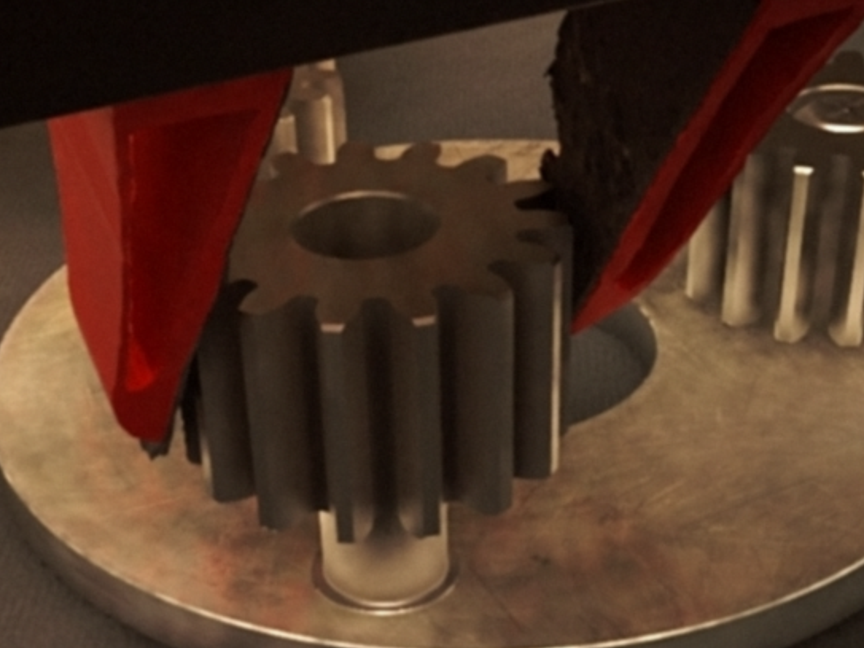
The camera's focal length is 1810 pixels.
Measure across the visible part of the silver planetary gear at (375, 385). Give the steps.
True size ≈ 4.1 cm
Opposite edges: (372, 528), (380, 159)
Size in pixels = √((380 - 372)² + (528 - 159)²) = 369 px
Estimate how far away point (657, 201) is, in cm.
17.4
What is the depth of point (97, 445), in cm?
23.9
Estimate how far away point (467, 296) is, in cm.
17.4
